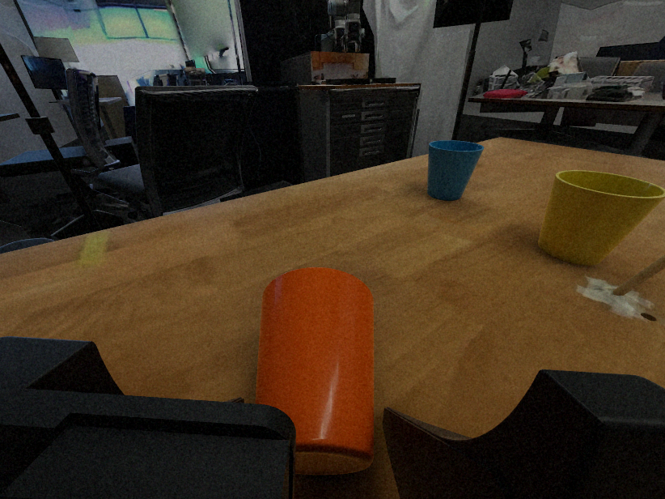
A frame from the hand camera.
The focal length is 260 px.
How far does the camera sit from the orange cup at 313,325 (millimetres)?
Approximately 134 millimetres.

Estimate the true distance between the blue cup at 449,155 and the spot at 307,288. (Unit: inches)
It's about 13.1 inches.

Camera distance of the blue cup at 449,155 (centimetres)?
37.5 centimetres.

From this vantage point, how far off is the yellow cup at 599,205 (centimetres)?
24.6 centimetres or so.

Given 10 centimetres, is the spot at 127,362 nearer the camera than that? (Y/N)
N

